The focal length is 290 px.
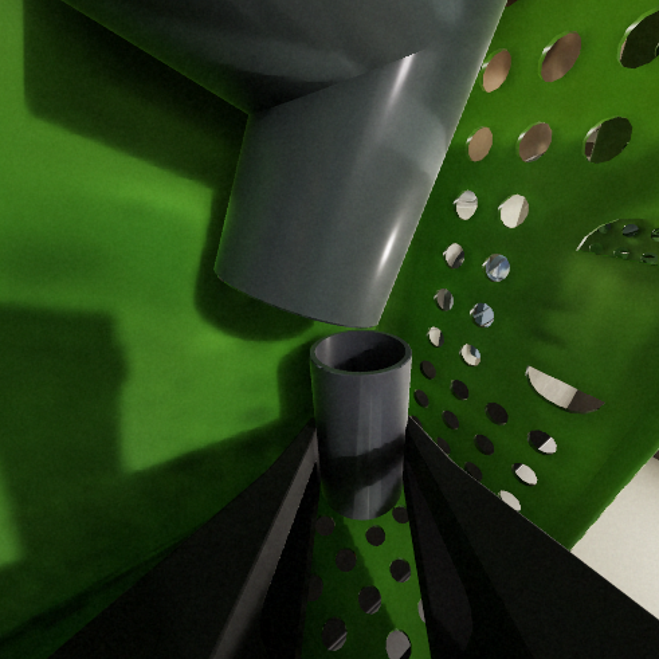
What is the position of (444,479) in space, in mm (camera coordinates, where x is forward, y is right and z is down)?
(60, 26, 33)

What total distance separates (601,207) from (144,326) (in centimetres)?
10.6

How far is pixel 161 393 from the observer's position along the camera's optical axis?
0.084m

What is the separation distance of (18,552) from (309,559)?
75mm

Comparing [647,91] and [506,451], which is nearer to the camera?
[647,91]

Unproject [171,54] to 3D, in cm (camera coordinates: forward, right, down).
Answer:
(4.1, -2.0, -3.6)

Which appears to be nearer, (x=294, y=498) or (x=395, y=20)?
(x=395, y=20)

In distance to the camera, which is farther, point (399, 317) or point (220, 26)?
point (399, 317)

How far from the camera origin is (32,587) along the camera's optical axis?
90mm

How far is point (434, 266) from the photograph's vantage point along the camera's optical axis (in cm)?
9.7

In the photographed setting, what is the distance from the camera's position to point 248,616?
0.138ft

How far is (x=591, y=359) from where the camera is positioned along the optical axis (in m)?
0.064

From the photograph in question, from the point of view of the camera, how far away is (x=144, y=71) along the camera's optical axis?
5.7 cm

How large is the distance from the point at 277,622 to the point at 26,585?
7.3 cm

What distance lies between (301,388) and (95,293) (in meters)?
0.067

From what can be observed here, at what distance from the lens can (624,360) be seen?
5.9cm

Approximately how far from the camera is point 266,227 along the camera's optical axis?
0.049 m
